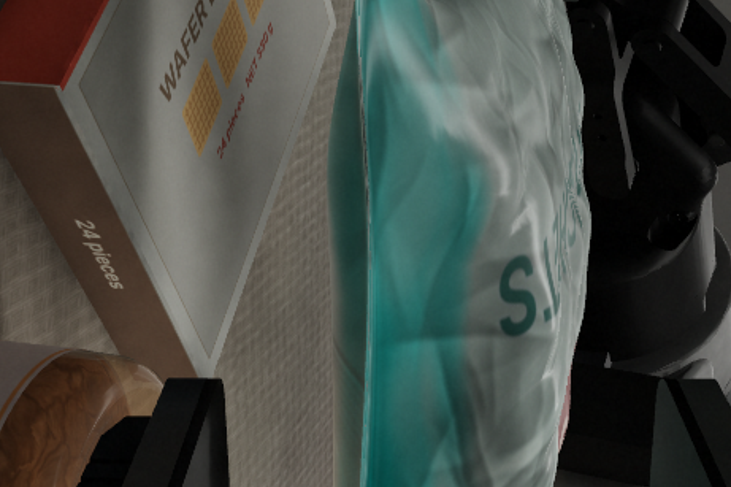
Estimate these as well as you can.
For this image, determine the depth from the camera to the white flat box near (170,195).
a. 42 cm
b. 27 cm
a
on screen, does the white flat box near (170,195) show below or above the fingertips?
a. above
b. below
a
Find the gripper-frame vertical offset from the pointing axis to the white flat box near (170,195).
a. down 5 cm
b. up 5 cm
a
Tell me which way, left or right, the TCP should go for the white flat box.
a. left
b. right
a
